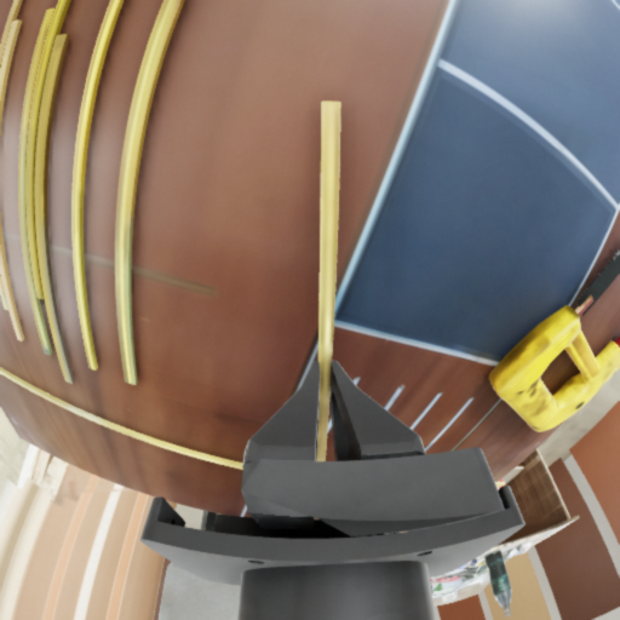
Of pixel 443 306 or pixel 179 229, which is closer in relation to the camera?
pixel 179 229

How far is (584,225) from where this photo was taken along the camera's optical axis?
0.13 metres

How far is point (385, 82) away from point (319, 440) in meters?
0.20

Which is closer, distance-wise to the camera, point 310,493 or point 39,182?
point 310,493

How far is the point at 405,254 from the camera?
148 mm

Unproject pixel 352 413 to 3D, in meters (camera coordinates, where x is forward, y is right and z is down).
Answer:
(0.096, 0.014, 0.034)

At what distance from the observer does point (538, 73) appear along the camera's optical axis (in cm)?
9.1

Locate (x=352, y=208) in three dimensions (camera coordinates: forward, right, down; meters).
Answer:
(0.136, 0.020, -0.047)

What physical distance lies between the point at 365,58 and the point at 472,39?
0.06 metres

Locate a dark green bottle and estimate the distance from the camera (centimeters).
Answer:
(500,578), 65.6 centimeters

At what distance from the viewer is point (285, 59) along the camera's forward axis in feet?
0.32

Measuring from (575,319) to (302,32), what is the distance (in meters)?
0.23

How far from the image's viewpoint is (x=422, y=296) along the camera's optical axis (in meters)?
0.16

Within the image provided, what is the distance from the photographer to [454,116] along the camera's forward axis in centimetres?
11.0

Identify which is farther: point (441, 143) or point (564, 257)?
point (564, 257)

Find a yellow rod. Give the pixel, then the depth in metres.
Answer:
(331, 155), 0.098 metres

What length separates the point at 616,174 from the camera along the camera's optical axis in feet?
0.37

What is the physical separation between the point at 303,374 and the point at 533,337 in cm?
16.1

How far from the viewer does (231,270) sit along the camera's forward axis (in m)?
0.15
